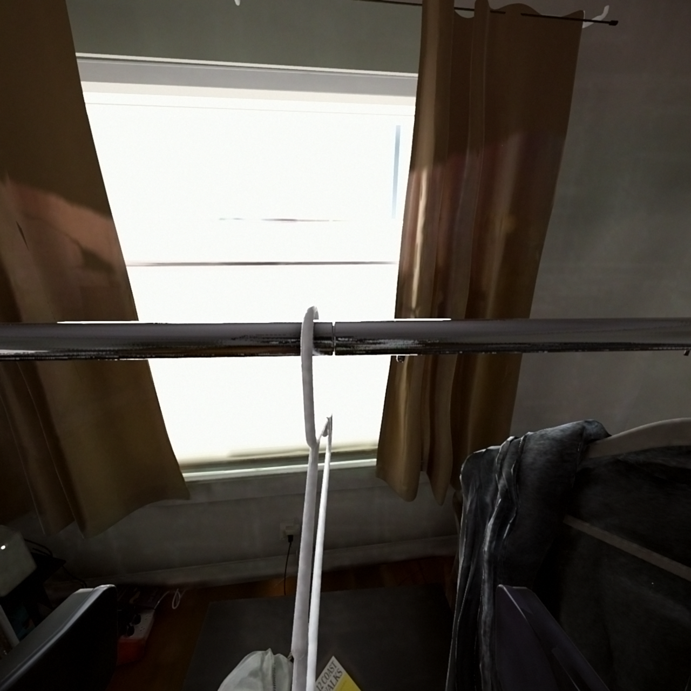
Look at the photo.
- Which of these is closer to the viewer: the spot at (433, 608) or the white clothes hanger at pixel (300, 641)?
- The white clothes hanger at pixel (300, 641).
- Checking: how far is the clothes rack at pixel (402, 333) from my camera right now?
- 7.0 in.
- Which of the spot at (265, 628) and the spot at (663, 259) is the camera farther from?
- The spot at (663, 259).
- Find the distance between the clothes rack at pixel (402, 333) and the spot at (265, 628).
- 51.4 in.
- How distant is the white clothes hanger at pixel (300, 641) from the spot at (663, 259)?
- 76.6 in.
